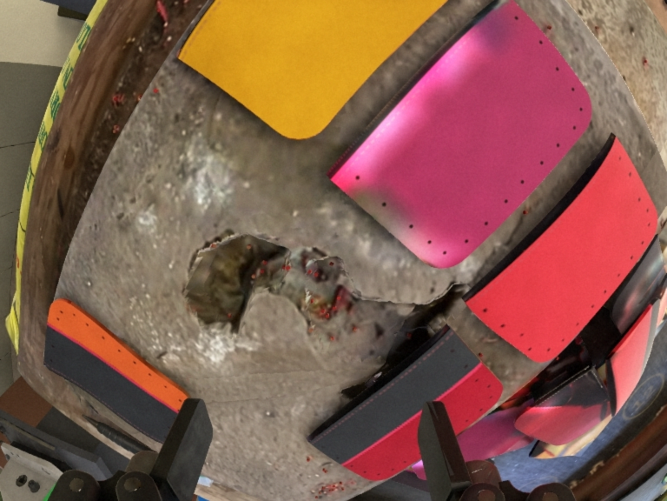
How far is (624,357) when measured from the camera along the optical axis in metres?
0.16

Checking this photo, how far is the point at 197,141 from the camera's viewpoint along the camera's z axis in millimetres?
129

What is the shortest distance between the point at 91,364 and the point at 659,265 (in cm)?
42.1

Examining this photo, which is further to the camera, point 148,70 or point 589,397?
point 589,397

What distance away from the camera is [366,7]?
10.4 centimetres

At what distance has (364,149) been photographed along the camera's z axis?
122mm

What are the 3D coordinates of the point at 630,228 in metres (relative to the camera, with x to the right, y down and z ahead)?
(0.157, -0.012, 0.128)

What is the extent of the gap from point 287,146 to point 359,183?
33mm

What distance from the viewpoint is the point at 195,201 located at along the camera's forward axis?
0.14 metres

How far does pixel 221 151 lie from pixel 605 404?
12.54 inches

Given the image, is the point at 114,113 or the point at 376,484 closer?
the point at 114,113

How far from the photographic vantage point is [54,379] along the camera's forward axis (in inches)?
8.87

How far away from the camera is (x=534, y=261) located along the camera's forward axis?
134 millimetres

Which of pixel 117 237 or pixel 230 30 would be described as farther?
pixel 117 237

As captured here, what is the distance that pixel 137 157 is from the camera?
132 millimetres

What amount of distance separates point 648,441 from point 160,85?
0.59 metres

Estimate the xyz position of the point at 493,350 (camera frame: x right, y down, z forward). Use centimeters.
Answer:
(8.7, 5.4, 16.3)
